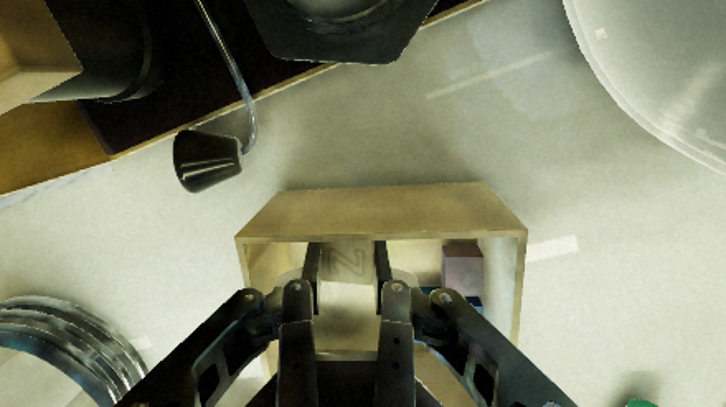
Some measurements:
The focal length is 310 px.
What's the camera depth reading for the paper towel holder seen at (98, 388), in centimeters? Round it.

About 25 cm.

If I want the fingers aimed exactly at the paper towel holder, how do I shift them without going forward, in centimeters? Round it.

It needs 20 cm to the left and 14 cm down.

